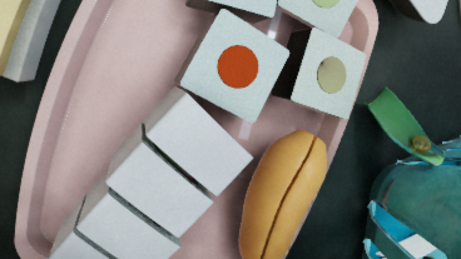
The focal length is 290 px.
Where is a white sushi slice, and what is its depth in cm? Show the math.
Location: (198, 153)
Edges: (175, 162), (215, 121)
Span in pixels = √((215 − 175)² + (162 − 121)²) = 57 px
Real span ≈ 2.1 cm
Depth = focal length × real span / span in pixels = 290 × 2.1 / 57 = 10.7 cm
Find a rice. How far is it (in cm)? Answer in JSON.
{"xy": [31, 21], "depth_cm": 9.1}
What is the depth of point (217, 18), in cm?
11.8
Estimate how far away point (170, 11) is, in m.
0.13
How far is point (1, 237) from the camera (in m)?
0.10
